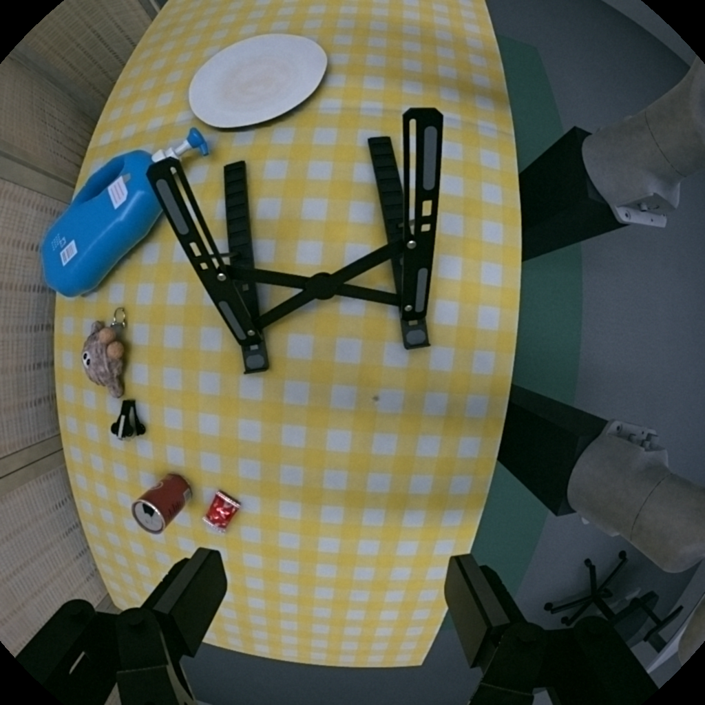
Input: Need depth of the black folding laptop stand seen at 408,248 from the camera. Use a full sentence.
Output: Looking through the camera, the black folding laptop stand seen at 408,248 is about 10.2 in away.
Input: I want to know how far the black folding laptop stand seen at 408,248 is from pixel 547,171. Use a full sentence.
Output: As the crow flies, the black folding laptop stand seen at 408,248 to pixel 547,171 is 17.2 in.
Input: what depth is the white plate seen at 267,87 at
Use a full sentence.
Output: The white plate seen at 267,87 is at a depth of 12.7 in.
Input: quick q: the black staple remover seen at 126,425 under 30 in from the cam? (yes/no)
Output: Yes
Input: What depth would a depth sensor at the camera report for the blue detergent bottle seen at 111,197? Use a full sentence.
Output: The blue detergent bottle seen at 111,197 is at a depth of 10.8 in.
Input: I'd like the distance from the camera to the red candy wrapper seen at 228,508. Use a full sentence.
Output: In camera coordinates, the red candy wrapper seen at 228,508 has a depth of 14.2 in.
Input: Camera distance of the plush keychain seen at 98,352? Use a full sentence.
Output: From the lens, the plush keychain seen at 98,352 is about 12.2 in away.
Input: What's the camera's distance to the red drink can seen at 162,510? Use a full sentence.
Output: Relative to the camera, the red drink can seen at 162,510 sits at a depth of 11.5 in.
